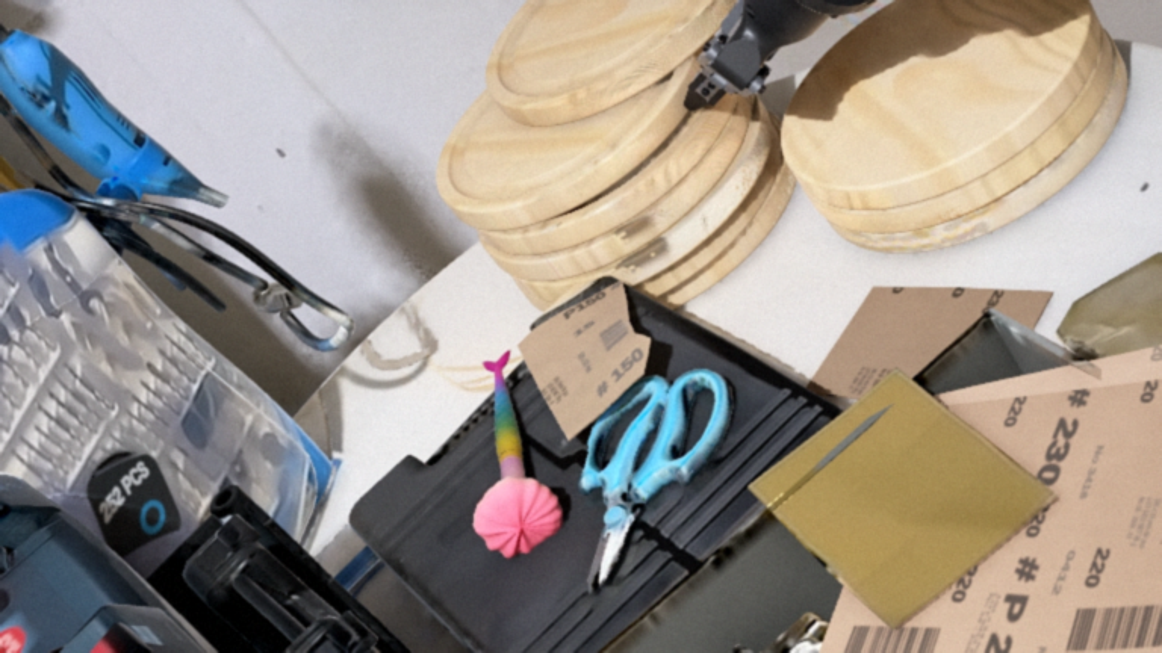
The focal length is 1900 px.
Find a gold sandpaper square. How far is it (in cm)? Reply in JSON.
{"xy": [917, 541], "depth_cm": 84.2}
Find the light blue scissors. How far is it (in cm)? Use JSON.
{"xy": [616, 475], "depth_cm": 102.9}
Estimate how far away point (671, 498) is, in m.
1.010
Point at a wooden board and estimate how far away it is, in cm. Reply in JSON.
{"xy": [956, 102], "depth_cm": 112.2}
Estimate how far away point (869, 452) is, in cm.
89.4
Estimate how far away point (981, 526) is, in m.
0.823
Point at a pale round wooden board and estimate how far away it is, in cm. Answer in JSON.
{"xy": [1096, 130], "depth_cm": 110.6}
